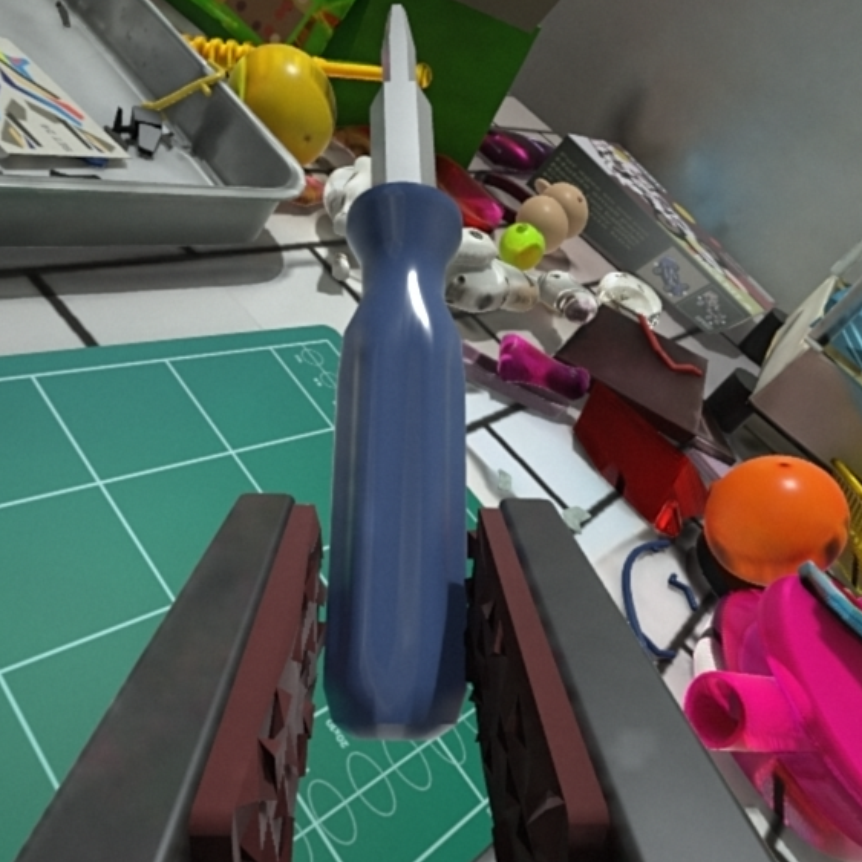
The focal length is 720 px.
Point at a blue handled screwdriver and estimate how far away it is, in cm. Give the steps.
Location: (412, 363)
Endpoints: (336, 372), (463, 372)
Size in pixels = 463 - 336 = 127 px
True size ≈ 1.4 cm
Depth = focal length * true size / size in pixels = 720 * 1.4 / 127 = 7.9 cm
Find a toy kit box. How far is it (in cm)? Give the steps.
Location: (633, 230)
Endpoints: (554, 150), (756, 315)
Size in pixels = sqrt((756 - 554)^2 + (315 - 150)^2) = 261 px
True size ≈ 22.6 cm
Depth = focal length * true size / size in pixels = 720 * 22.6 / 261 = 62.3 cm
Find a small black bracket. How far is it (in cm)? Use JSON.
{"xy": [147, 140], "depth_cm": 36.5}
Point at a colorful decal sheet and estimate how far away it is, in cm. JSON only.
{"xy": [9, 75], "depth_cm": 34.9}
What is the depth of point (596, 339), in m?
0.436
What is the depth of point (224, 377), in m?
0.290
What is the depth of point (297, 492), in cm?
26.9
